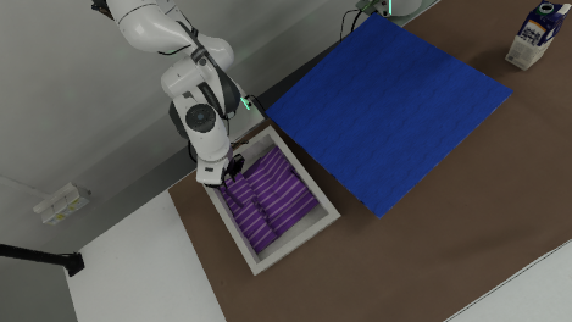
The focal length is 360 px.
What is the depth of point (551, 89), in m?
1.046
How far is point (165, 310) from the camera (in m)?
1.141
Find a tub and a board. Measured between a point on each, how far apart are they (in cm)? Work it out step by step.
Tub: pixel (262, 262), depth ≈ 102.5 cm
Board: pixel (407, 84), depth ≈ 107.7 cm
Gap in the image plane ≈ 67.0 cm
Depth gap = 107.7 - 102.5 = 5.2 cm
Distance = √(gap in the image plane² + depth gap²) = √(67.0² + 5.2²) = 67.2 cm
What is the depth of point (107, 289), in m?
1.230
